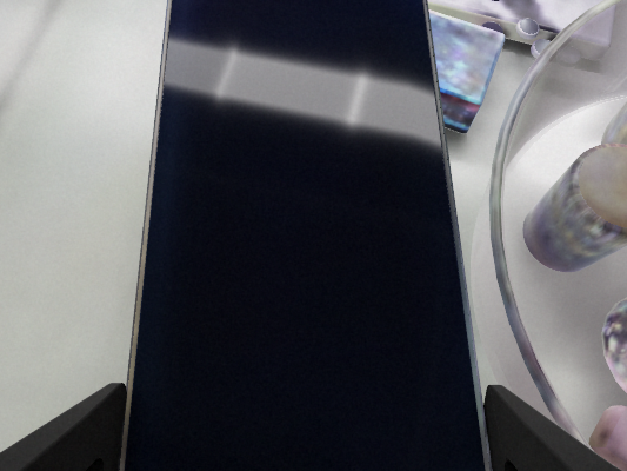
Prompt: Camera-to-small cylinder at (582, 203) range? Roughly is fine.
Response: 15 cm

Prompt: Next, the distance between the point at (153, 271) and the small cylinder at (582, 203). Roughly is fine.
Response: 12 cm

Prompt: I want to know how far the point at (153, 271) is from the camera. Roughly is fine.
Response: 12 cm

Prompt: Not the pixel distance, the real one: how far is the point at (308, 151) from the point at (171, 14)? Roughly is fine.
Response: 6 cm

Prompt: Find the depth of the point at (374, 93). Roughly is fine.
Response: 14 cm

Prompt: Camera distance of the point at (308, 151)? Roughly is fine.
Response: 13 cm

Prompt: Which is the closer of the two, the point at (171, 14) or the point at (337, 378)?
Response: The point at (337, 378)

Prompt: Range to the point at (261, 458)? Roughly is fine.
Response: 10 cm

